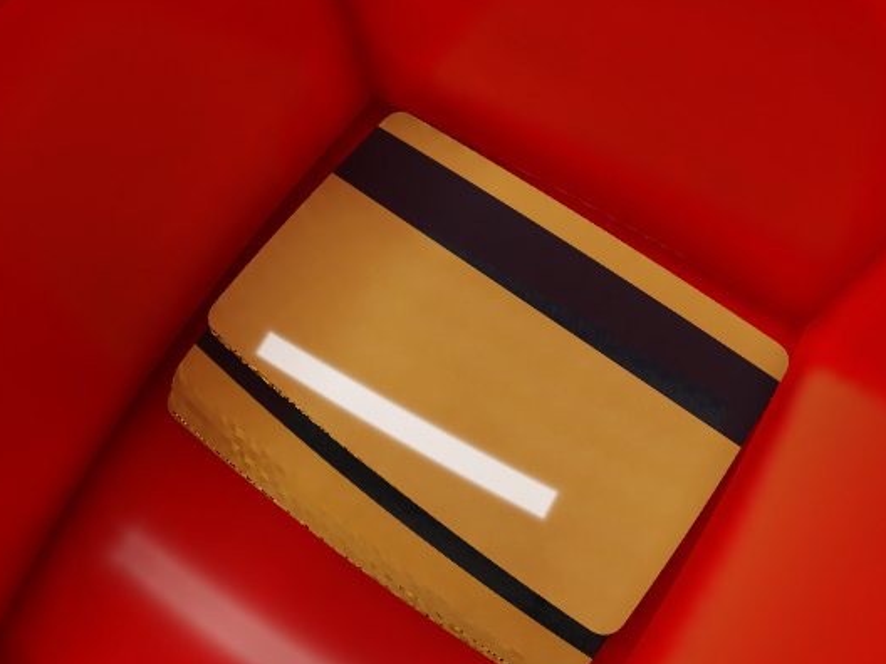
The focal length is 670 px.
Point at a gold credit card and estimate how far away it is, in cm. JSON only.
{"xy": [579, 477], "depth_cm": 9.7}
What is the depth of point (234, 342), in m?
0.105
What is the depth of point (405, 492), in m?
0.096
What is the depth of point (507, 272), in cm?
10.9
